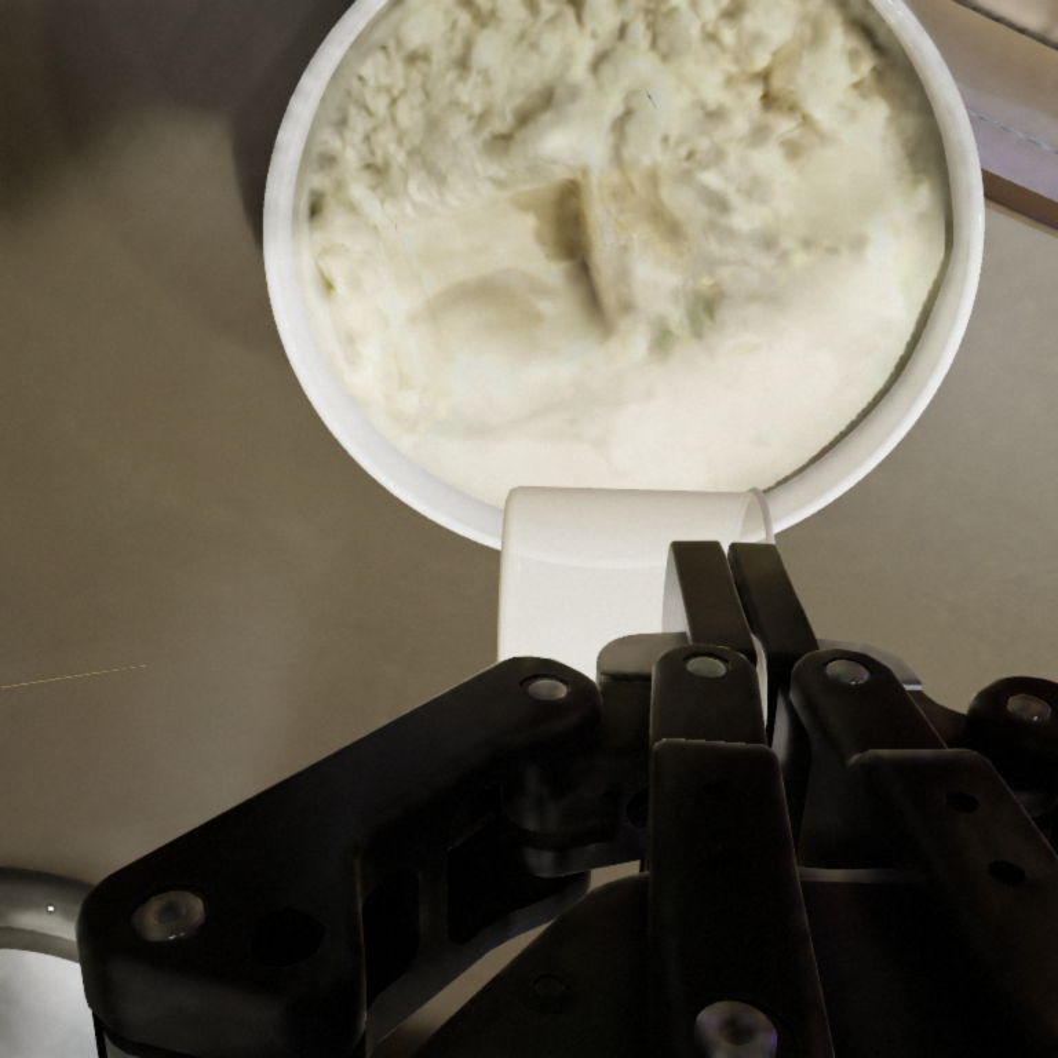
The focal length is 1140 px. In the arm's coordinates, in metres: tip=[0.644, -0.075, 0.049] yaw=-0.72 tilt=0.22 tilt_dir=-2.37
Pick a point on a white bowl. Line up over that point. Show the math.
White bowl: at (933, 371)
Where the gripper would land: (677, 286)
Error right in the image ≈ 0.062 m
Error up in the image ≈ -0.016 m
Image right, in the arm's axes = (cos(yaw), sin(yaw)) = (cos(-0.72), sin(-0.72)) = (0.752, -0.659)
Image up, in the arm's axes = (-sin(yaw), cos(yaw)) = (0.659, 0.752)
Move = error right × image right + error up × image up = 0.062 × (0.752, -0.659) + (-0.016) × (0.659, 0.752) = (0.036, -0.053) m
Target = tip + move = (0.644, -0.075) + (0.036, -0.053) = (0.680, -0.128) m
Distance to move = √(0.036² + (-0.053)²) = 0.064 m
Already lined up (within 0.02 m)? 0.064 ≥ 0.02, so no
